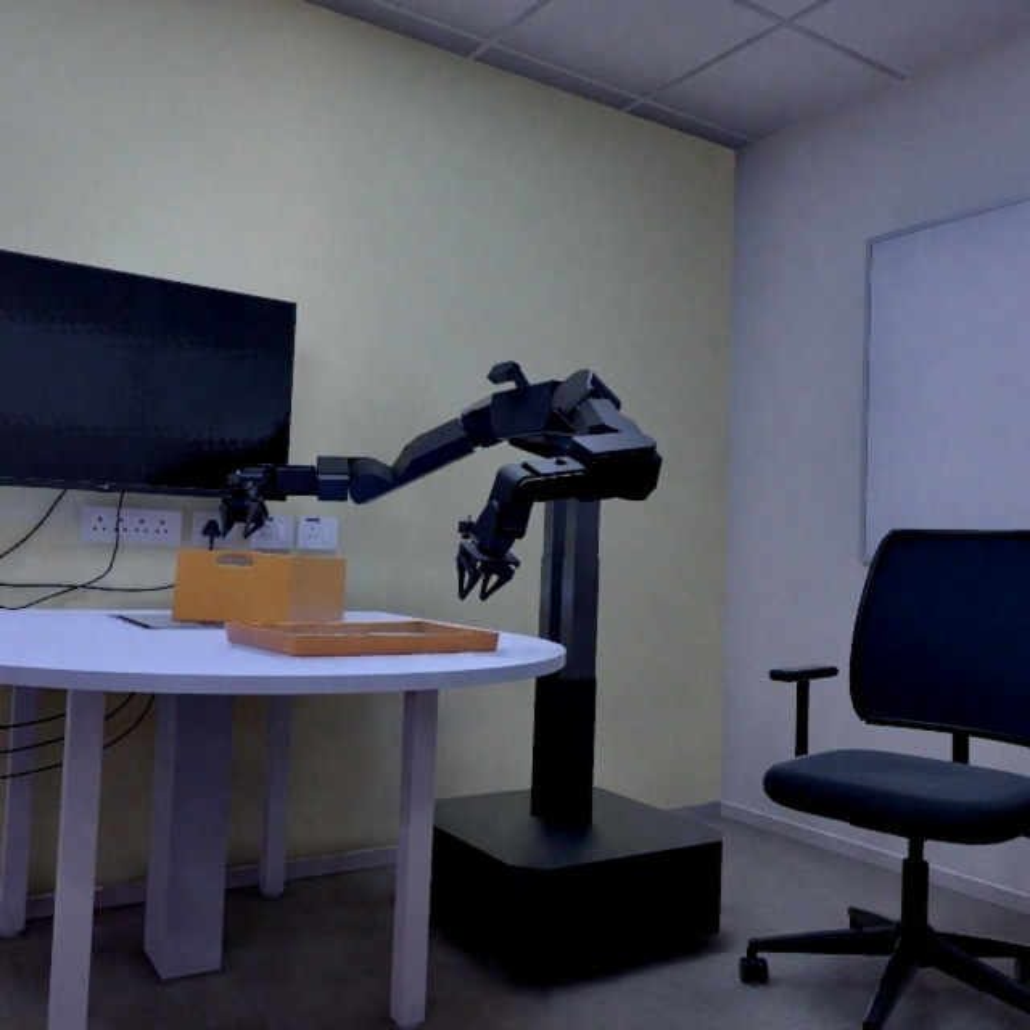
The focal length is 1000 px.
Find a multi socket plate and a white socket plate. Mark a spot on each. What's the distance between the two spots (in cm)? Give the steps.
Multi socket plate: at (161, 531), depth ≈ 254.2 cm
White socket plate: at (314, 536), depth ≈ 276.1 cm
Gap in the image plane ≈ 34.4 cm
Depth gap = 276.1 - 254.2 = 21.9 cm
Straight-line distance = √(gap in the image plane² + depth gap²) = √(34.4² + 21.9²) = 40.8 cm
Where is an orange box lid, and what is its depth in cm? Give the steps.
Position in the image: (430, 641)
Edge pixels: (228, 640), (498, 638)
Span in the image = √((498 - 228)² + (640 - 638)²) = 270 px
Real span ≈ 45.8 cm
Distance = focal length · real span / span in the image = 1000 · 45.8 / 270 = 169.6 cm
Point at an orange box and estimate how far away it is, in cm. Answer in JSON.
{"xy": [292, 583], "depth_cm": 205.8}
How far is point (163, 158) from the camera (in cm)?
257.5
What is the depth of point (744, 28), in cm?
285.0
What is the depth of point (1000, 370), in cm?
278.0
